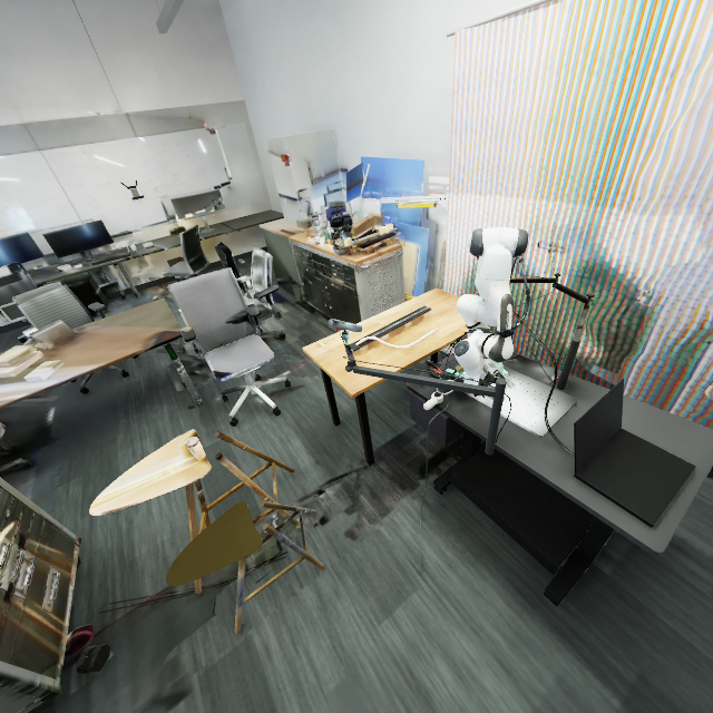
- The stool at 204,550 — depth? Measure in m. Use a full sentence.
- The stool at 204,550 sits 1.40 m from the camera.
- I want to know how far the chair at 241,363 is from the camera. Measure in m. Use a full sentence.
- From where the picture was taken, the chair at 241,363 is about 2.45 m away.
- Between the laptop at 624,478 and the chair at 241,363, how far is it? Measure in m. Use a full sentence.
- Taking depth into account, the chair at 241,363 and the laptop at 624,478 are 2.27 m apart.
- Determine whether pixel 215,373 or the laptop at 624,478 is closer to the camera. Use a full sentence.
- Of the laptop at 624,478 and pixel 215,373, the one nearer the lens is the laptop at 624,478.
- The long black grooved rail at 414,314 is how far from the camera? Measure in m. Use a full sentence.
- The long black grooved rail at 414,314 has a depth from the camera of 2.18 m.
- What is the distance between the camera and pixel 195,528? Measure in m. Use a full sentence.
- The range from the camera to pixel 195,528 is 1.54 m.
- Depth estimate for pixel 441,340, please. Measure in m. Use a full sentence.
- The camera depth at pixel 441,340 is 2.01 m.
